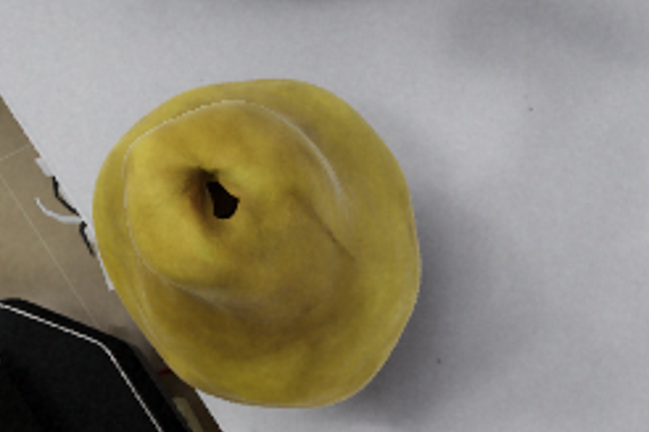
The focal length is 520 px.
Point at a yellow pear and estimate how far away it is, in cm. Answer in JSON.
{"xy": [307, 304], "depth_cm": 8.0}
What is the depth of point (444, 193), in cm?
16.0
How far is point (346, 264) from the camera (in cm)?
8.6
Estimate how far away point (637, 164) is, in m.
0.17
